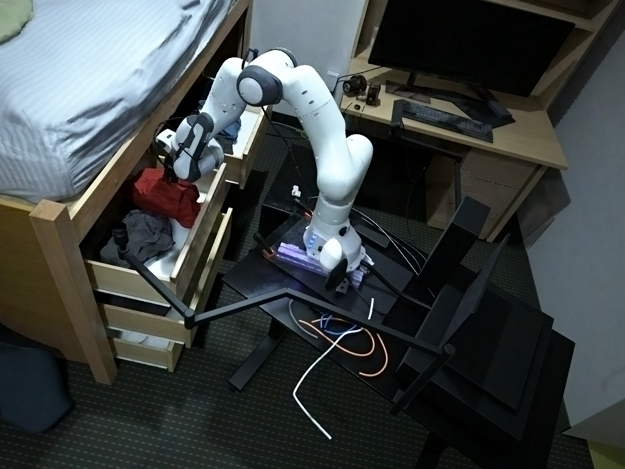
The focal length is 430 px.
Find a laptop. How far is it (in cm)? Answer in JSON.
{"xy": [508, 330], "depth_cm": 135.2}
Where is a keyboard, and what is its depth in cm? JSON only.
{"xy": [426, 113], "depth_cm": 228.2}
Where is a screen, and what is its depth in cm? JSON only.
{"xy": [491, 35], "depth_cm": 219.8}
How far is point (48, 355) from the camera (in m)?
1.658
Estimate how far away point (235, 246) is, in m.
2.467
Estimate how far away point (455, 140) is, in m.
2.236
